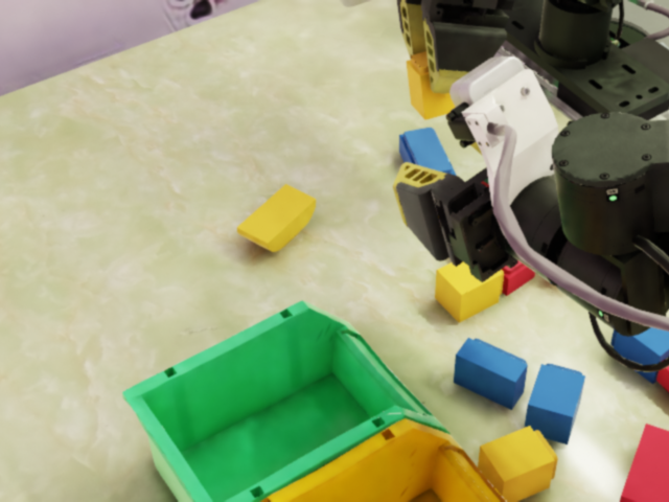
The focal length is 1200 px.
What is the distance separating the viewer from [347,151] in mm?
1058

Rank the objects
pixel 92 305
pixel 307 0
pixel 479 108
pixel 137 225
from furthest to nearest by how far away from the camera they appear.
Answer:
1. pixel 307 0
2. pixel 137 225
3. pixel 92 305
4. pixel 479 108

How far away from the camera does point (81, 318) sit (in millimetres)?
924

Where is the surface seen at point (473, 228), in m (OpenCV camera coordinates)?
(0.085, -0.014, 0.732)

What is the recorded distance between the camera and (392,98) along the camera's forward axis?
1.109 metres

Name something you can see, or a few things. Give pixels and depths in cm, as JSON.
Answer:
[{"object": "green container", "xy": [297, 360], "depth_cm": 84.4}, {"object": "blue toy brick", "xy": [551, 386], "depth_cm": 82.6}, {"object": "red toy brick", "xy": [652, 473], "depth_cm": 78.3}, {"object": "yellow toy brick", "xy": [298, 211], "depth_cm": 96.8}]

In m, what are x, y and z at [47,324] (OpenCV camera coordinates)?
(-0.220, 0.056, 0.920)

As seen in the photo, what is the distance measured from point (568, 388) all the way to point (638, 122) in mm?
248

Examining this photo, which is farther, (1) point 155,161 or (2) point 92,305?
(1) point 155,161

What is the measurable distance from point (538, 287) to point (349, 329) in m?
0.174

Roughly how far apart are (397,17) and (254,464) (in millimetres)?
552

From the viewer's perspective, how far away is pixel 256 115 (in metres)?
1.096

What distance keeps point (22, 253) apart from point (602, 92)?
522 millimetres

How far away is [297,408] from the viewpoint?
2.803 feet

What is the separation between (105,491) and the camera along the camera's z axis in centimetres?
81.2

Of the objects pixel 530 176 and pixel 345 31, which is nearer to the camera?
pixel 530 176

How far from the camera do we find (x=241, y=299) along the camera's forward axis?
93.4 centimetres

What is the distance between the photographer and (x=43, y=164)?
105.3 cm
